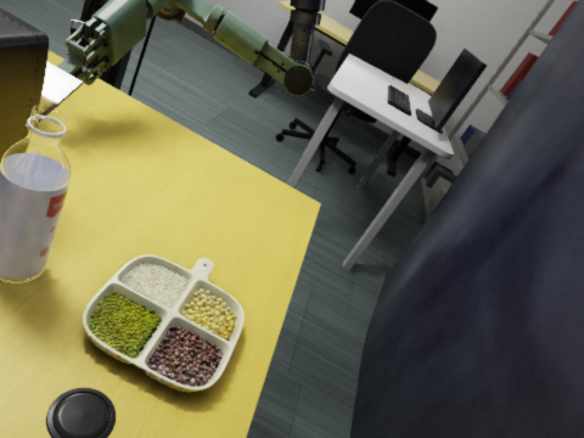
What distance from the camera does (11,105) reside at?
0.516m

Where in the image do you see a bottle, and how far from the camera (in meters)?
(22, 169), 0.402 meters

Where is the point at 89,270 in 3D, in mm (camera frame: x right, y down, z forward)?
(-241, 62, 536)

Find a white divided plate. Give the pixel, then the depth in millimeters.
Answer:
[174,318], 517 millimeters

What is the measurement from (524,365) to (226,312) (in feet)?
2.196

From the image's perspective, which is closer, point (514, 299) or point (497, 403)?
point (497, 403)

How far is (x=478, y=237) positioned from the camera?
4.652 feet

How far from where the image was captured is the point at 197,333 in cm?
51.9

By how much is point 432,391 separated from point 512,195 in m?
0.618

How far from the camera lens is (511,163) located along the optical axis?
4.912 feet

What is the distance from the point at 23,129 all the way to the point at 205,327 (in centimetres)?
33.6

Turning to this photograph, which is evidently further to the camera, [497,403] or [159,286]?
[497,403]

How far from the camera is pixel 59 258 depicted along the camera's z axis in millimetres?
529

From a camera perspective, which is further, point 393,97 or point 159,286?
point 393,97

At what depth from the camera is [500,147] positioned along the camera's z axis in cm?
169.0

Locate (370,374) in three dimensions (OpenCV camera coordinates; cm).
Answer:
(27.9, 55.4, 163.3)

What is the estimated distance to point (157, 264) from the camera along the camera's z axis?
58.1 cm

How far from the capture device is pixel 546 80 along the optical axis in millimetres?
1606

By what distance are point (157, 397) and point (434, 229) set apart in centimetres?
167.2
